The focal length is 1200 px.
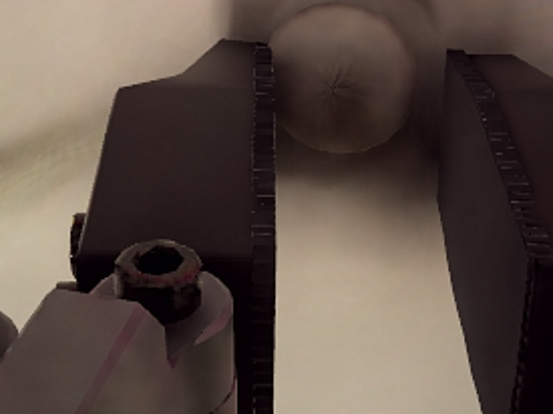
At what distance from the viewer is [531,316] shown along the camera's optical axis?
83mm

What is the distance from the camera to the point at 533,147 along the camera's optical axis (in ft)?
0.309

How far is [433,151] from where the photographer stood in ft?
0.396

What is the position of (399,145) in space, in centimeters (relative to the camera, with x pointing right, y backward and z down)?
(1.2, -12.1, -0.6)

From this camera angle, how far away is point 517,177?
0.089 m

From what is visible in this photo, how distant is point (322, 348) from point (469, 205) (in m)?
0.044

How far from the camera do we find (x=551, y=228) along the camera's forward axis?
0.276ft

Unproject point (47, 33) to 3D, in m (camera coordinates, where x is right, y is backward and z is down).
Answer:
(-0.025, -0.129, -0.019)

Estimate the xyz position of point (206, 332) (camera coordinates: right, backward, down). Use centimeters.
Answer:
(-0.4, -7.2, 0.7)

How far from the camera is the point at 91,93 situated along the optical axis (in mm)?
132

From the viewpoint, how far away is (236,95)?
10.1 centimetres

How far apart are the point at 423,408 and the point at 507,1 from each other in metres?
0.059

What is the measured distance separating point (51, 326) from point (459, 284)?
5.6 centimetres

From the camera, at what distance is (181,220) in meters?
0.084

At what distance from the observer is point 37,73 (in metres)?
0.133
